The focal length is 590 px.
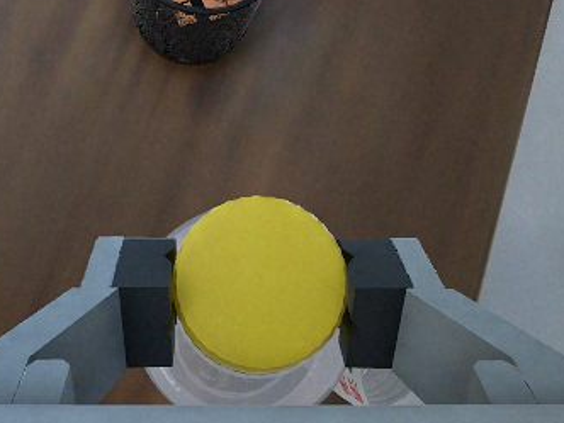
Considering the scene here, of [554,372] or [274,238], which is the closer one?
[554,372]

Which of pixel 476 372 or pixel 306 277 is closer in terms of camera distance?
pixel 476 372

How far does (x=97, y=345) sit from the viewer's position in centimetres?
9.2

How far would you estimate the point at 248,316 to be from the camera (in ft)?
0.324

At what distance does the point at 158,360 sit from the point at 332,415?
47 millimetres

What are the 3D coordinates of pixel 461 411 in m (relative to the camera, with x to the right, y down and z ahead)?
(0.019, 0.021, 0.066)

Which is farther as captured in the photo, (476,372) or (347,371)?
(347,371)

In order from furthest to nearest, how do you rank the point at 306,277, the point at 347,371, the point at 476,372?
the point at 347,371 → the point at 306,277 → the point at 476,372

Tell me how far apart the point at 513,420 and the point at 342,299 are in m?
0.039

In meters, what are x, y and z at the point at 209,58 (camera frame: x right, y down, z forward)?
(-0.049, -0.101, 0.382)

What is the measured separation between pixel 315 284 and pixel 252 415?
4.0 centimetres

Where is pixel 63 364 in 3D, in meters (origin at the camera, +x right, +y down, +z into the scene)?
(-0.029, 0.020, 0.076)

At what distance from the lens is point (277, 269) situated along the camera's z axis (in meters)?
0.101

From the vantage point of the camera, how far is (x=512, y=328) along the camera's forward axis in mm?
90

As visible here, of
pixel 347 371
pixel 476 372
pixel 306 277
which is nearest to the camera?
pixel 476 372

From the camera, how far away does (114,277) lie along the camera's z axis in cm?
9.5

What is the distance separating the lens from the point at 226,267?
100 millimetres

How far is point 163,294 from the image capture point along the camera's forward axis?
0.095 metres

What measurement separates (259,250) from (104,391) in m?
0.035

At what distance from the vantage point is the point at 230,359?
9.7 cm

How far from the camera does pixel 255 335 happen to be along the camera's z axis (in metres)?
0.098
